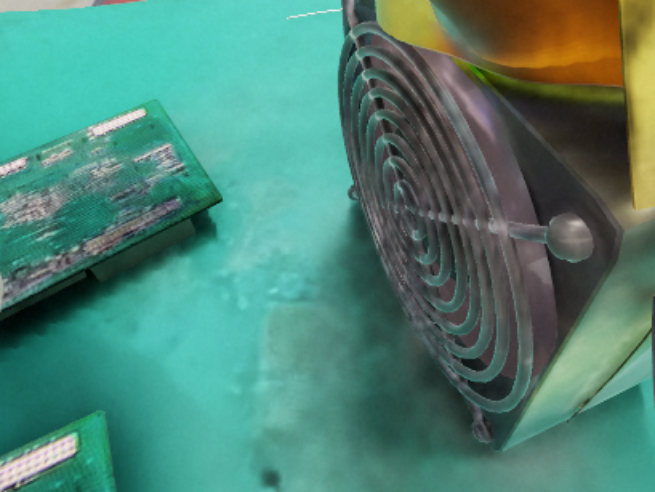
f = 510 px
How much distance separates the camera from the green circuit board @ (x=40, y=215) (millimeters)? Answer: 230 millimetres
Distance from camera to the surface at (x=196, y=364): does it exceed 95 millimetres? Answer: yes
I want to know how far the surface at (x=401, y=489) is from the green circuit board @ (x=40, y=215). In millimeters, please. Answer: 183 millimetres
